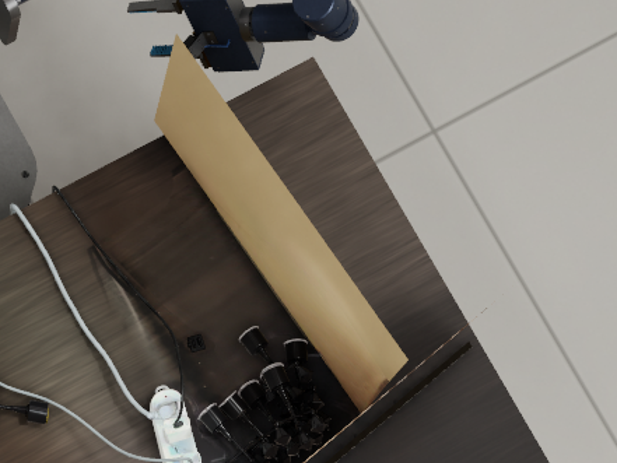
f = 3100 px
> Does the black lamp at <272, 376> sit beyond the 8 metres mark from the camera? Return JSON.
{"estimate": false}
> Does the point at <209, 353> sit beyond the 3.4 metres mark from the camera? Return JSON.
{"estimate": true}
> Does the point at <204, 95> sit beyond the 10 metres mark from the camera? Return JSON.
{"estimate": false}
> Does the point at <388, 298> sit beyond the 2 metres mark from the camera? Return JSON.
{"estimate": true}
